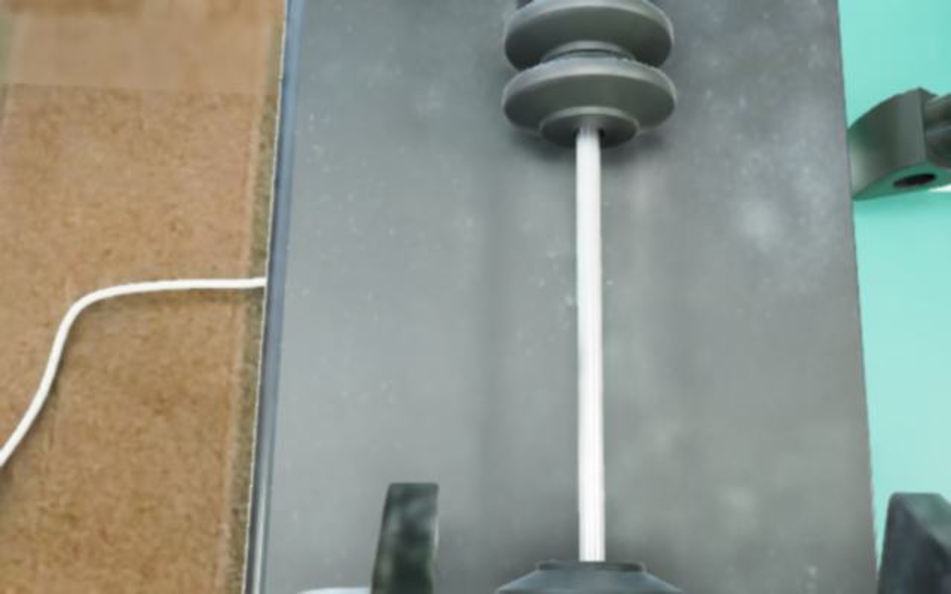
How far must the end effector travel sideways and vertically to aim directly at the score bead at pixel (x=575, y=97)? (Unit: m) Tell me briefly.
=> 0.008 m left and 0.060 m up.
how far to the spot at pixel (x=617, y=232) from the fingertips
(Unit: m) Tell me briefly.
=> 0.071 m from the fingertips.
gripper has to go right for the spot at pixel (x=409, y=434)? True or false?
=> False
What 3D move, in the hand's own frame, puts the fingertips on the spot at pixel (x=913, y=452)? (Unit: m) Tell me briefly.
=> It's 0.104 m right, 0.052 m down and 0.150 m forward.
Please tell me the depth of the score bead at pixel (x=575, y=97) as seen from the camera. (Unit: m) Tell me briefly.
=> 0.196 m from the camera.
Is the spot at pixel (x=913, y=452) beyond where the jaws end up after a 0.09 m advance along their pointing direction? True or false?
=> True
